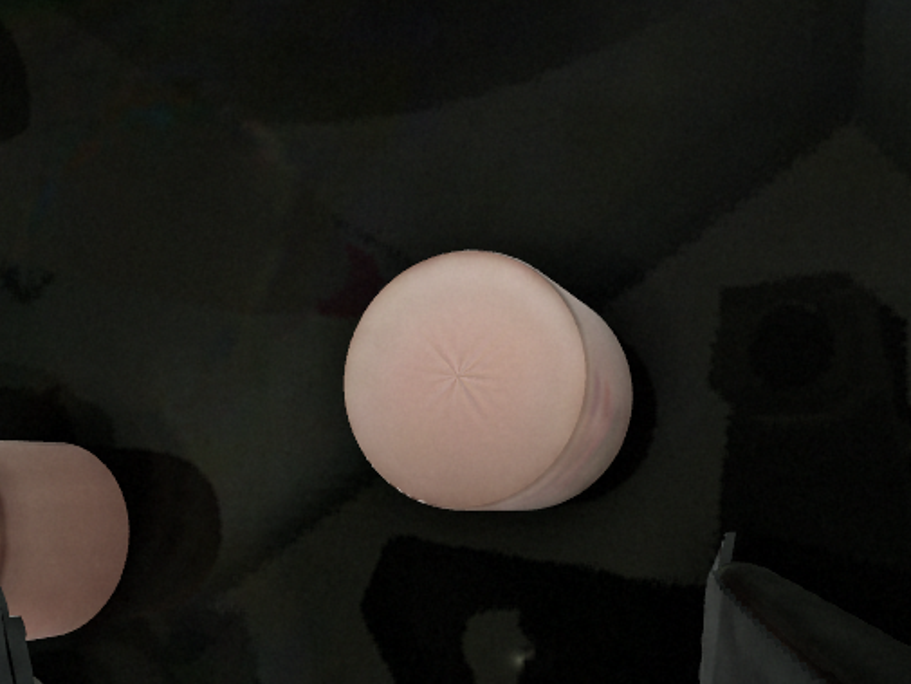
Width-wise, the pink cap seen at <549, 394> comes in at 1 inch.
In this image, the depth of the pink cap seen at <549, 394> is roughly 3 inches.
